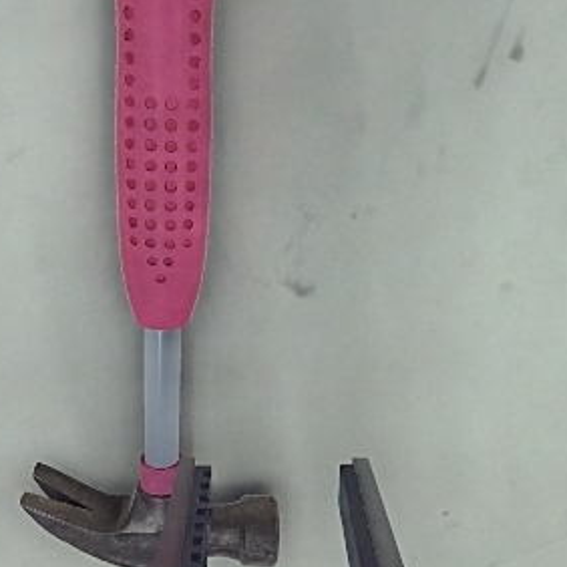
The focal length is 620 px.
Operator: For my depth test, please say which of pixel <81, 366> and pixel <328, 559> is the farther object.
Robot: pixel <328, 559>
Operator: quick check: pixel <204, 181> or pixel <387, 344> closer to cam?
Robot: pixel <204, 181>
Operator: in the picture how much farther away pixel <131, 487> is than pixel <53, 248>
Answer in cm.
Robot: approx. 3 centimeters
